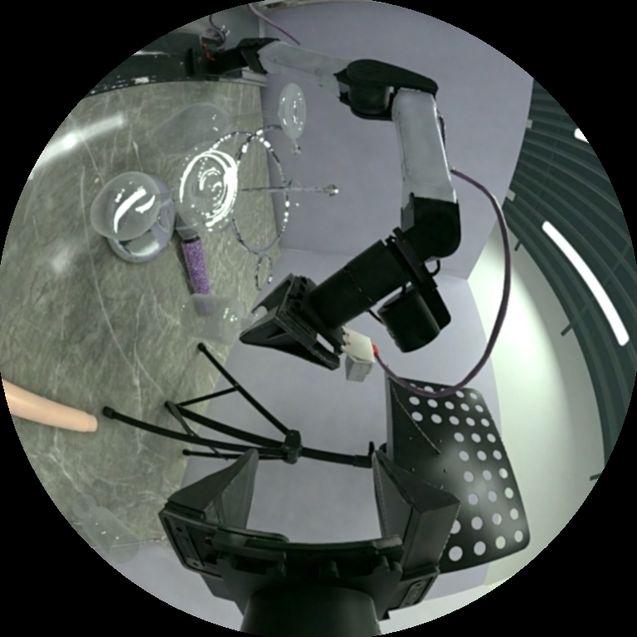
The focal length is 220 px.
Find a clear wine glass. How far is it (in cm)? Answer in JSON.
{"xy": [208, 320], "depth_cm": 26.4}
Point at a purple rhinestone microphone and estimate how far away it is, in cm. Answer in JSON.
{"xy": [200, 275], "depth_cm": 40.4}
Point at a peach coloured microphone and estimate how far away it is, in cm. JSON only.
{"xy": [89, 425], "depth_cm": 16.4}
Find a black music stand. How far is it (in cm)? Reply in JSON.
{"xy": [430, 448], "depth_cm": 29.2}
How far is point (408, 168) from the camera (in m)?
0.198
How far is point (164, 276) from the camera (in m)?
0.342
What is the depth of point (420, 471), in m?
0.253
